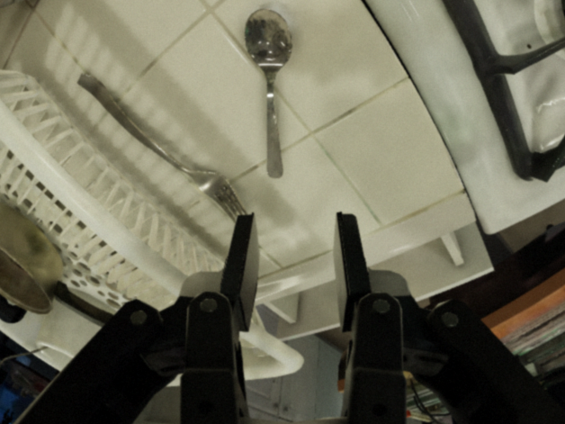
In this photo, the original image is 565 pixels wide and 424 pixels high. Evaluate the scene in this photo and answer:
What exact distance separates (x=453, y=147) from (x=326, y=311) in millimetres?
393

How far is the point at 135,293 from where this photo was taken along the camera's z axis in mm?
357

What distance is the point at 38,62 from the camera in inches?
8.58

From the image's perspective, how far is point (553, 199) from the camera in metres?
0.247

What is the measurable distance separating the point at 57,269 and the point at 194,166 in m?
0.256

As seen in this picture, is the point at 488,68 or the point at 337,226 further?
the point at 488,68

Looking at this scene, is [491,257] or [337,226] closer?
[337,226]

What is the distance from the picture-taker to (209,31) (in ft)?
0.643

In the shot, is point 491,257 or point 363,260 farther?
point 491,257

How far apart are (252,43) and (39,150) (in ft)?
0.457

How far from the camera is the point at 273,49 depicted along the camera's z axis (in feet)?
0.655

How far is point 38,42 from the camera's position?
0.676 feet

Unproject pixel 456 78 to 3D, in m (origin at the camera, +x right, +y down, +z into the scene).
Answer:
(0.121, -0.090, 0.202)

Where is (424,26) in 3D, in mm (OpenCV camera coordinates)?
(91, -117, 183)

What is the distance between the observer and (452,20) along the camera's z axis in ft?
0.575

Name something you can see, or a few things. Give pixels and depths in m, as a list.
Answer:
- small metal pan (22,260): 0.305 m
- small silver spoon (273,48): 0.199 m

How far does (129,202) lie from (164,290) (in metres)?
0.083

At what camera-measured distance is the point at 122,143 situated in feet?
0.867
